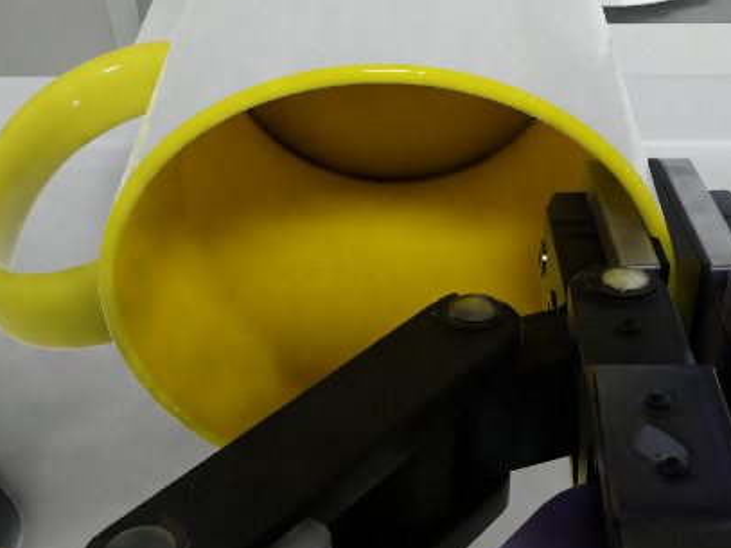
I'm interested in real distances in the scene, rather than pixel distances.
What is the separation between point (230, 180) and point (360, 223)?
0.032m

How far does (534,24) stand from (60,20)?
394 mm

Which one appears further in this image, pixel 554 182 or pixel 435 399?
pixel 554 182

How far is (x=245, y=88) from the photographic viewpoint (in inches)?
4.85

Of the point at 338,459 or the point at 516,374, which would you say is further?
the point at 516,374

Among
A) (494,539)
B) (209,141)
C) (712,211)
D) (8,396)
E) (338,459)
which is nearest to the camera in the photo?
(338,459)

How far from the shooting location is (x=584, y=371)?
0.105 metres

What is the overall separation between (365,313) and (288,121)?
0.051 meters

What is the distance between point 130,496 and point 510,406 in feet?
1.006

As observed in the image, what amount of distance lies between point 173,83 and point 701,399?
3.32 inches

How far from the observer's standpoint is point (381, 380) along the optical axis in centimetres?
10.5

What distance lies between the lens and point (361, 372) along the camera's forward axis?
4.17 inches

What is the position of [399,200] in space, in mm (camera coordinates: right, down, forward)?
(8, -16, 228)

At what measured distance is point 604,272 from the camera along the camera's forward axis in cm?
12.2

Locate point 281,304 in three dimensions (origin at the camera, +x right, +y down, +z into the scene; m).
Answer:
(-0.016, 0.006, 0.195)

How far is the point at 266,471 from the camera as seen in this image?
9.3 cm

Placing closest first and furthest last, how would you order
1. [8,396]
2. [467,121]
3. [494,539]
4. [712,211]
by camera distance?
[712,211]
[467,121]
[8,396]
[494,539]

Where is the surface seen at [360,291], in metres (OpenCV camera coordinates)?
(-0.001, 0.004, 0.206)

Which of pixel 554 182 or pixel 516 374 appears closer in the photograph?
pixel 516 374

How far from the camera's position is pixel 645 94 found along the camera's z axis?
0.291 metres

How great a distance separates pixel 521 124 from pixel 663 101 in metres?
0.083

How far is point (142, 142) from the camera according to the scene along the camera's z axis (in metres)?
0.137

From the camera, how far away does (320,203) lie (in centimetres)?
22.2
